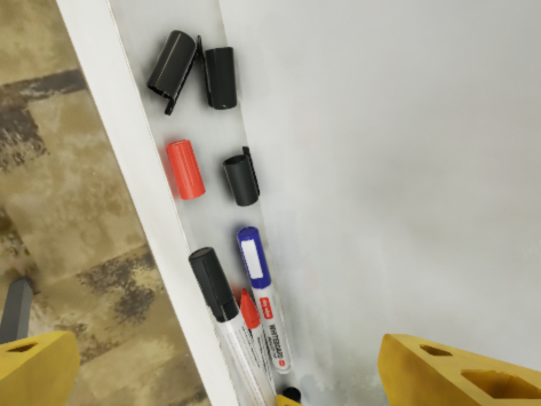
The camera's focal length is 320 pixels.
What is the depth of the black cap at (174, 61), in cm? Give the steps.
Real span ~ 3.4 cm
Edges: (160, 95), (187, 34)
Apparent span = sqrt((187 - 160)**2 + (95 - 34)**2) = 67 px
Distance from the camera = focal length * real span / apparent span = 320 * 3.4 / 67 = 16.2 cm
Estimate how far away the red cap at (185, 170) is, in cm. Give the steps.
Real span ~ 3.5 cm
Edges: (176, 140), (194, 197)
Apparent span = sqrt((194 - 176)**2 + (197 - 140)**2) = 60 px
Distance from the camera = focal length * real span / apparent span = 320 * 3.5 / 60 = 18.7 cm
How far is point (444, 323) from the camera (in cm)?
12.6
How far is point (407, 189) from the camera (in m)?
0.118
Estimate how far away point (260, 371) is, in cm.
19.0
